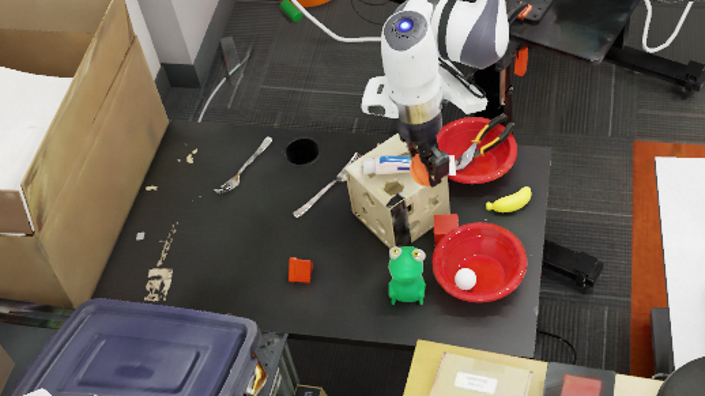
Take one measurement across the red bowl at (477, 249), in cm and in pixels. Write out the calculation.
True span ≈ 17.6 cm
Edge pixels: (431, 262), (526, 262)
Apparent span = 526 − 431 = 95 px
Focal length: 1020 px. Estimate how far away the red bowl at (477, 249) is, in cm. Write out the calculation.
Distance = focal length × true span ÷ apparent span = 1020 × 17.6 ÷ 95 = 189.0 cm
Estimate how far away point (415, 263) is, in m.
1.845
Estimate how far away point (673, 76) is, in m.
3.174
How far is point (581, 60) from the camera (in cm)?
204.8
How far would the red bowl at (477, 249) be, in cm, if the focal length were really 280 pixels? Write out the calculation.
Distance = focal length × true span ÷ apparent span = 280 × 17.6 ÷ 95 = 51.9 cm
